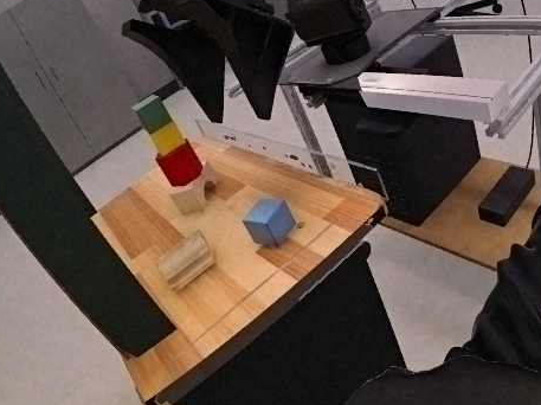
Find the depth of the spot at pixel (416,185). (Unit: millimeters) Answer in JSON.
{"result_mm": 804}
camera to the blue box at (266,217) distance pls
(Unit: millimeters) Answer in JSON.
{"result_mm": 362}
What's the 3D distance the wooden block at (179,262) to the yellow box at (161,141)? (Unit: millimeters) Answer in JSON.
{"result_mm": 143}
